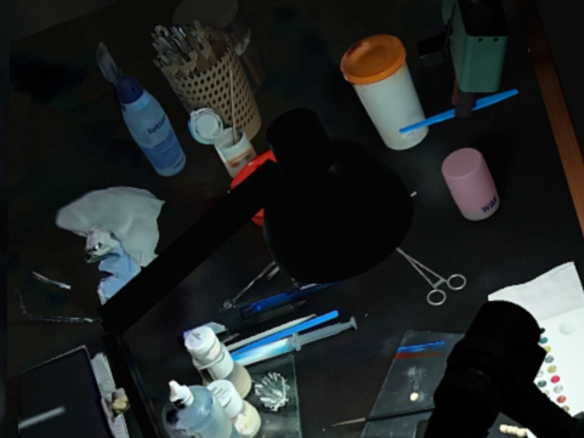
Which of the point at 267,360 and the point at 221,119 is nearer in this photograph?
the point at 267,360

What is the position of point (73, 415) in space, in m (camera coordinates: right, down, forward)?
(-0.237, 0.214, 2.170)

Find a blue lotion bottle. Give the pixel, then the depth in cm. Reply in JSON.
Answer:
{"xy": [154, 141], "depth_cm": 241.2}

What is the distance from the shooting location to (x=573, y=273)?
208.9cm

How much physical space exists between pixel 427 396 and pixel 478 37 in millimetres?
371

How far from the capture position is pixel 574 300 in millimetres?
2062

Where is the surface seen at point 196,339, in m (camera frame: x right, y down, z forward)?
(-0.101, 0.126, 2.090)

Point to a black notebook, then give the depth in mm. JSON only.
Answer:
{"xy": [72, 390], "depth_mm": 2196}

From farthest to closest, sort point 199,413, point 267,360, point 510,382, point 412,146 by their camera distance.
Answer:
point 412,146 > point 267,360 > point 199,413 > point 510,382

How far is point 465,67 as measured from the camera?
2060 mm

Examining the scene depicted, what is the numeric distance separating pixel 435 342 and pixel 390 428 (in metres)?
0.115

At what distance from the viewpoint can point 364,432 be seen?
202.8cm

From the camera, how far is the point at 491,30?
204.1cm

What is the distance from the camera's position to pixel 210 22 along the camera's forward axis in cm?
243.9

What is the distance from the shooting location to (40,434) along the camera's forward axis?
2170 millimetres

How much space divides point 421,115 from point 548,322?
37.2 centimetres

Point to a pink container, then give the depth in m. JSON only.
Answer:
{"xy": [475, 188], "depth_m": 2.163}

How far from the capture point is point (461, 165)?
2164 millimetres

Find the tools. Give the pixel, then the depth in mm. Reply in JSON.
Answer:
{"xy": [183, 57], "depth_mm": 2360}

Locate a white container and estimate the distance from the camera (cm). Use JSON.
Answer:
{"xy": [384, 86], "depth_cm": 225.6}

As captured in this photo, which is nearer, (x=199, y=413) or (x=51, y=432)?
(x=199, y=413)

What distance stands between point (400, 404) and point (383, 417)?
0.023 m
